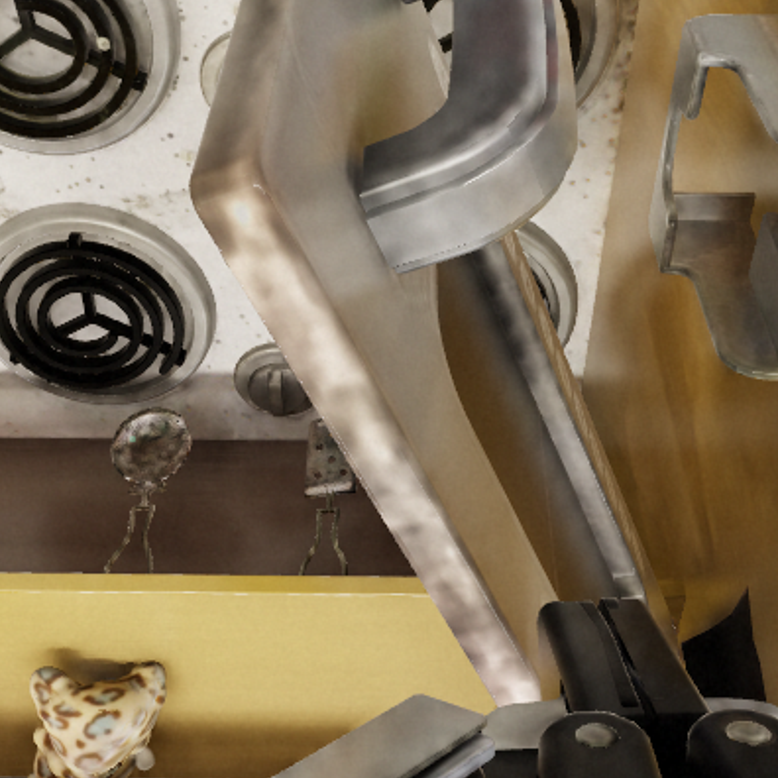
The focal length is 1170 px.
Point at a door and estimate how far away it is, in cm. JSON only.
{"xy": [427, 311], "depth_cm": 19.0}
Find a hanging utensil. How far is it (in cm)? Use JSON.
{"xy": [138, 448], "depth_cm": 63.4}
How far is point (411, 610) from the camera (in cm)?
43.9
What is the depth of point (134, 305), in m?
0.637
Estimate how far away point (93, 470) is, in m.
0.701
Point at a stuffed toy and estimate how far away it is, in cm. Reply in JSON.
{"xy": [89, 753], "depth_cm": 43.1}
